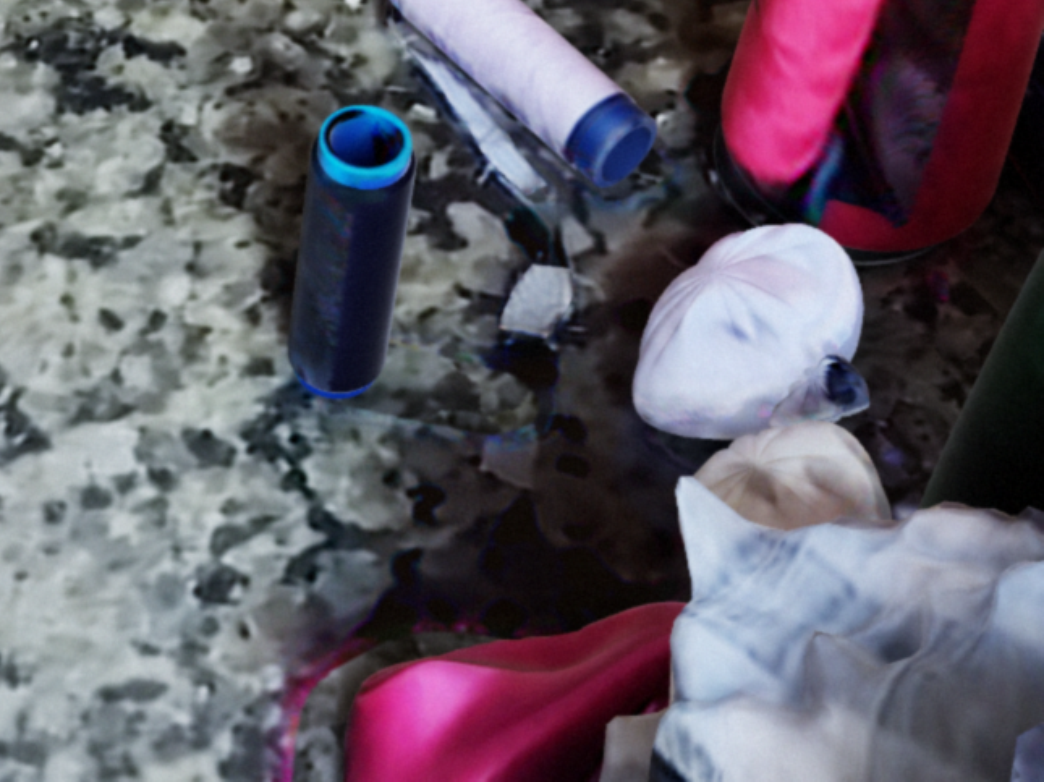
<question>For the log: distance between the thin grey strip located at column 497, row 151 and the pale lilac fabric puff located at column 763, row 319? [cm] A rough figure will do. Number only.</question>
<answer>7</answer>
